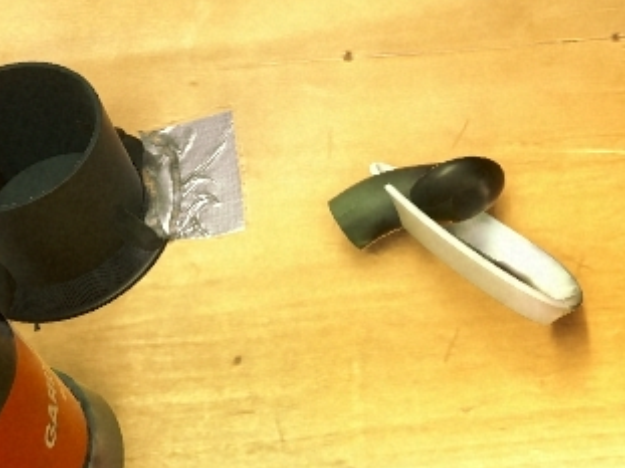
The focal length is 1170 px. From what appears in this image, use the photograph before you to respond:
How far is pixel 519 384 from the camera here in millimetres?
479

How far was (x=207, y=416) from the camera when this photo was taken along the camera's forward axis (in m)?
0.499

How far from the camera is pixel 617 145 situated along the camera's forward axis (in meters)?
0.531

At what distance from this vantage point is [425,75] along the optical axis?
0.573 metres

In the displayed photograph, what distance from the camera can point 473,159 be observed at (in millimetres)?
489

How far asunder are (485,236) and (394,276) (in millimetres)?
44

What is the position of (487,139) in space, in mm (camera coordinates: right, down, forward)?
(82, -45, 546)

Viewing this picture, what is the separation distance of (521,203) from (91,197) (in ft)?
0.613

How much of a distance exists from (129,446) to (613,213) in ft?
0.751

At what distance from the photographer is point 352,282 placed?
0.520 meters

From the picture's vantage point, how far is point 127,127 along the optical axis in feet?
1.932

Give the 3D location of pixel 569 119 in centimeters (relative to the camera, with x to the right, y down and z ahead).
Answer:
(12.2, -5.4, 54.3)

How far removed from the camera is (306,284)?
52.3 centimetres

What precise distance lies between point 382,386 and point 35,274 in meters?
0.159
